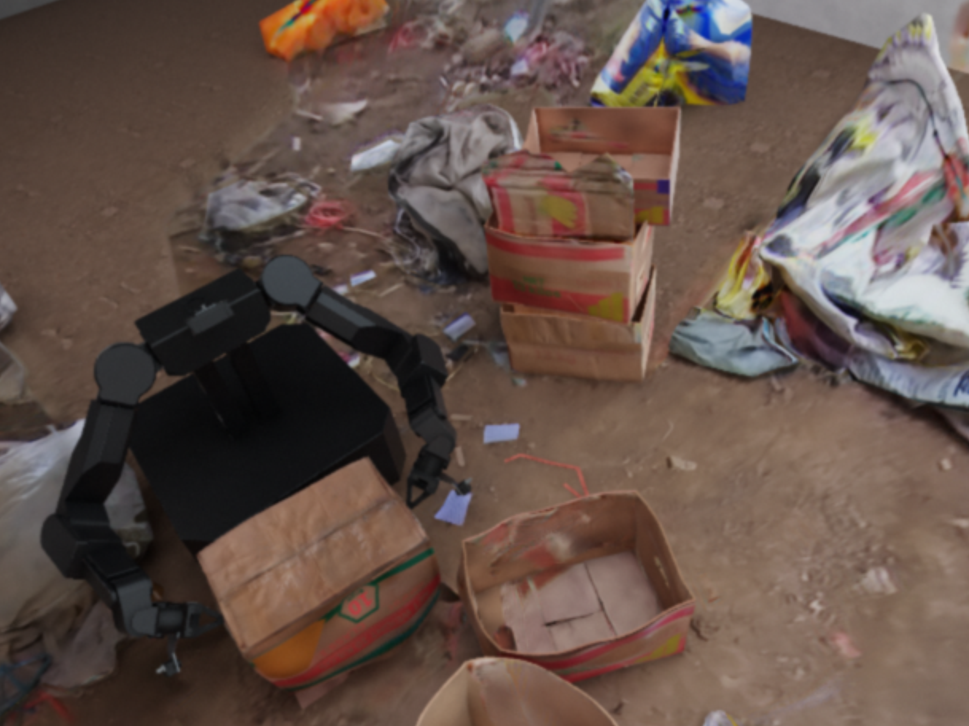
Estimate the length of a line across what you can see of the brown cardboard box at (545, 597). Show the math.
Actual size ≈ 46.3 cm
Opposite edges: (469, 619), (675, 561)
Size in pixels = √((675 − 469)² + (619 − 561)²) = 214 px
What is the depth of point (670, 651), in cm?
175.7
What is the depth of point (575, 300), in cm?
217.1
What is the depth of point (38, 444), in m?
2.169
